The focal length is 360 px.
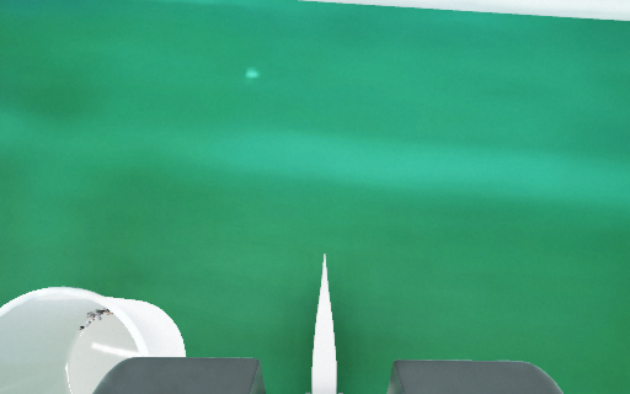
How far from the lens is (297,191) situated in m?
0.19

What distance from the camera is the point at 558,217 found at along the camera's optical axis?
18.0cm

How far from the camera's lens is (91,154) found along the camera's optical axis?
0.20 meters

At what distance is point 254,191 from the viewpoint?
0.617ft

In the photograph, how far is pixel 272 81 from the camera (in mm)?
201

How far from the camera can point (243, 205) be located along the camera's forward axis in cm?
18.7

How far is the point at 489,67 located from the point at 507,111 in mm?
27

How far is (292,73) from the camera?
0.20 meters

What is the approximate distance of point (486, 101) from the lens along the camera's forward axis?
0.637ft

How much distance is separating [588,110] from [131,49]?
252 mm

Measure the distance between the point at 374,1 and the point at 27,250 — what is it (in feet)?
0.75

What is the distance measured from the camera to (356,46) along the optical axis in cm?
20.4

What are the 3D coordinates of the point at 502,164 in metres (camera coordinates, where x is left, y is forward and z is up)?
(-0.096, 0.186, 0.017)

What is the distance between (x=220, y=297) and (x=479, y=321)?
0.404 ft

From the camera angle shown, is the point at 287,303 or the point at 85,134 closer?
the point at 287,303

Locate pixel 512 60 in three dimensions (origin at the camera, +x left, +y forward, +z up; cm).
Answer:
(-10.8, 19.9, 7.4)

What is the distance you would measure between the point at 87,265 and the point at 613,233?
0.851 ft

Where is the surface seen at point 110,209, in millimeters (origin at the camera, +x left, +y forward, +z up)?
(106, 189, -7)

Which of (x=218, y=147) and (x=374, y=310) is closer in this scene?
(x=374, y=310)

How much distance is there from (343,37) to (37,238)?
194 mm
